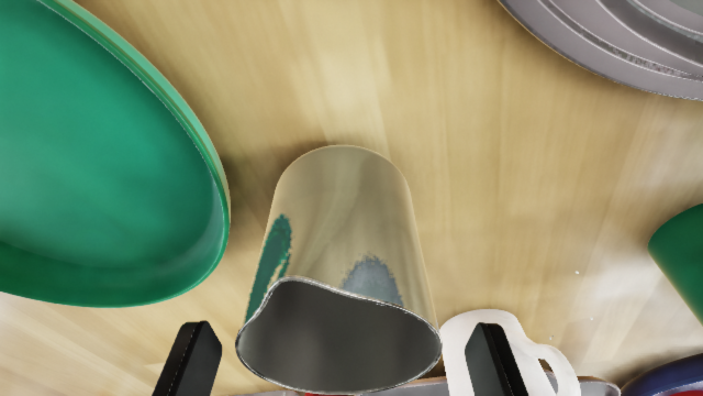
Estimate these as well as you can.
Which one is more in the foreground, the silver metal pitcher at x=375, y=323 or the surface at x=249, y=241? -> silver metal pitcher at x=375, y=323
From the camera's point of view, is the surface at x=347, y=63 more than 55 millimetres away? -> yes
Does the surface at x=497, y=85 lie farther from the camera than the surface at x=480, y=199? -> no
